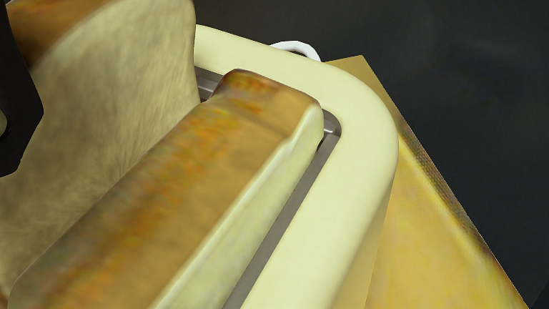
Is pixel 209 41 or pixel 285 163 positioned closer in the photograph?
pixel 285 163

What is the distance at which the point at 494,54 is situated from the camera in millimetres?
589

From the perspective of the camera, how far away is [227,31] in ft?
1.539

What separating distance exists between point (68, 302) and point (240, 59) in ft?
0.429

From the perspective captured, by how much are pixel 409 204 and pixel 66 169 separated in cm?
28.1

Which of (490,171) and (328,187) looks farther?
(490,171)

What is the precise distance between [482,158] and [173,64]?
0.578 meters

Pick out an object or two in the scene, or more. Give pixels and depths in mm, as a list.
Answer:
- bread slice (151,229): 144 mm

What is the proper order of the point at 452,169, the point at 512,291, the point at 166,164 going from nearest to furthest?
the point at 166,164 → the point at 512,291 → the point at 452,169

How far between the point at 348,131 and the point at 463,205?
23.48 inches

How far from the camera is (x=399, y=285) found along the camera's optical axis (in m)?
0.362

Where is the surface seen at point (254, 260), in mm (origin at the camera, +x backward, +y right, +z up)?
(-183, -6, -31)

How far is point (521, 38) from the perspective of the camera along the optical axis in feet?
1.894

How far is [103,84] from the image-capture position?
0.539 feet

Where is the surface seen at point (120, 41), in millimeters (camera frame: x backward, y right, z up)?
(-164, -41, 30)

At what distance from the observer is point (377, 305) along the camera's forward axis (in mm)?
353

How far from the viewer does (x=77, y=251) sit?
0.139 m

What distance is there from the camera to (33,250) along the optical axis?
16.2cm
